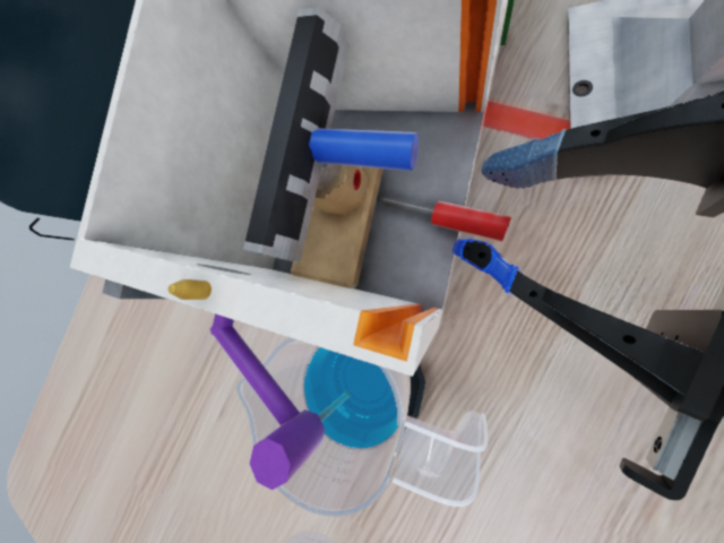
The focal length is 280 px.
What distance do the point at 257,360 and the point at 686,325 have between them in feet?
0.563

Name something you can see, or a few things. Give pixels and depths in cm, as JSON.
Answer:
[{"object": "sooty burner", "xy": [303, 91], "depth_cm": 12.5}]

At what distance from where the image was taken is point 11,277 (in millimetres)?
1193

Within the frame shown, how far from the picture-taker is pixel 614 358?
3.68 inches

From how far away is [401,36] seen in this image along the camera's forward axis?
0.466 ft

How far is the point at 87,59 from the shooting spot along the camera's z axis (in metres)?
0.405

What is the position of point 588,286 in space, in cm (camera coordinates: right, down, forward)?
(16.0, 1.1, 20.0)

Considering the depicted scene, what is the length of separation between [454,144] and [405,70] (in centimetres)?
5.4

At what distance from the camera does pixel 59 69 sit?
1.287ft

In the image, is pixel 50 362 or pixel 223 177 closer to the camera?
pixel 223 177

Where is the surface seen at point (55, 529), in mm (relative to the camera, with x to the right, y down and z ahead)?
(-366, 309, 341)

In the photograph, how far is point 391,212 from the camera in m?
0.197

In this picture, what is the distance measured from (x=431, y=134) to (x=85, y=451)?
506 mm

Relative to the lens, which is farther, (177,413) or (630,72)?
(177,413)

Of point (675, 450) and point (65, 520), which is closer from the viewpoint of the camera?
point (675, 450)

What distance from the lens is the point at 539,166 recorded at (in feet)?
0.401

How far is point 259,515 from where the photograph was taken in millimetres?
261

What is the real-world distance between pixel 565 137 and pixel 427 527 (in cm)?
27.2
